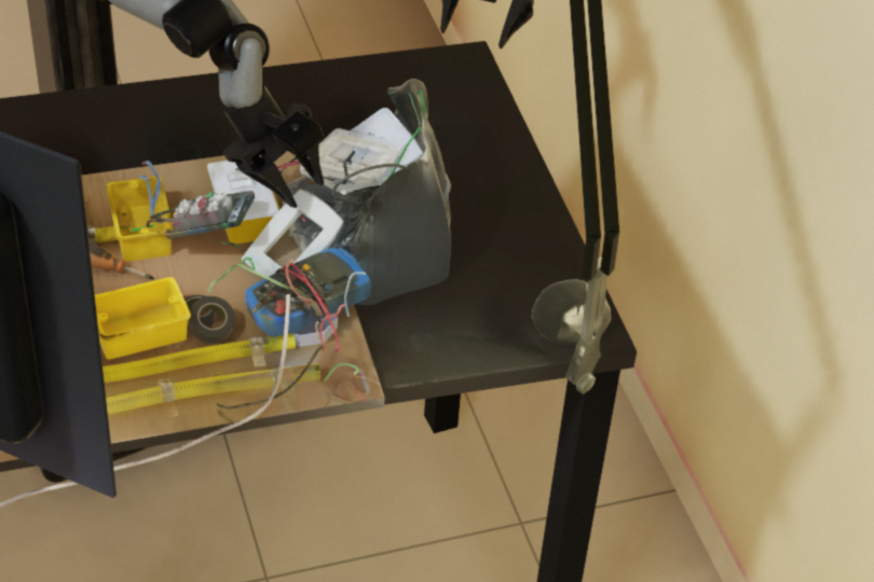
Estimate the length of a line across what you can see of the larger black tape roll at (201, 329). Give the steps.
Physical span ≈ 5.6 cm
Edges: (203, 341), (218, 297)
Span in pixels = sqrt((218 - 203)^2 + (341 - 297)^2) = 46 px
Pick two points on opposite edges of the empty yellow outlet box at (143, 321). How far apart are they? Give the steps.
Physical span ≈ 7.7 cm
Edges: (134, 285), (150, 349)
Span in pixels = sqrt((150 - 134)^2 + (349 - 285)^2) = 66 px
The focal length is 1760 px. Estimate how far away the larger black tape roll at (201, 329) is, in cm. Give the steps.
Depth = focal length * physical span / span in pixels = 1760 * 5.6 / 46 = 214.3 cm
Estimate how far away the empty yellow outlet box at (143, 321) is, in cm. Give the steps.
Depth = focal length * physical span / span in pixels = 1760 * 7.7 / 66 = 205.3 cm
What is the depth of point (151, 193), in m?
2.225
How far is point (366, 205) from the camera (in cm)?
209.7
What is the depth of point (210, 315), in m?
2.081
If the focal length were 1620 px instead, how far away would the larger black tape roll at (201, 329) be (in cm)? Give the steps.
Depth = focal length * physical span / span in pixels = 1620 * 5.6 / 46 = 197.2 cm
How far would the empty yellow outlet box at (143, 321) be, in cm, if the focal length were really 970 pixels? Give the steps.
Depth = focal length * physical span / span in pixels = 970 * 7.7 / 66 = 113.2 cm
